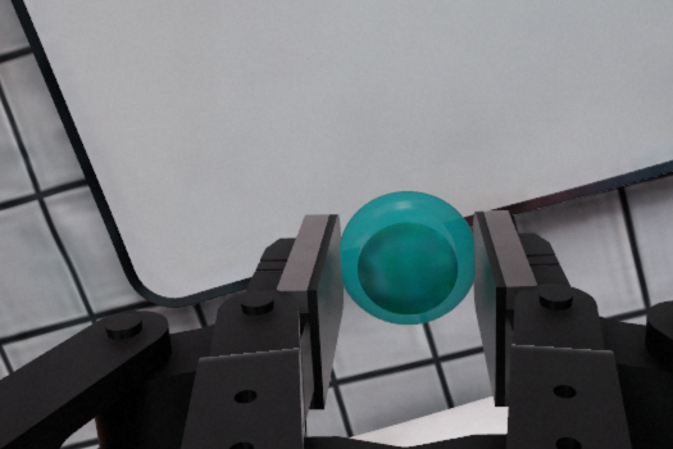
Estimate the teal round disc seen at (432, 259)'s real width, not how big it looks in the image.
The breadth of the teal round disc seen at (432, 259) is about 2.8cm.
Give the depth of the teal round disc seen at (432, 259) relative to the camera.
Relative to the camera, the teal round disc seen at (432, 259) sits at a depth of 15.0cm.
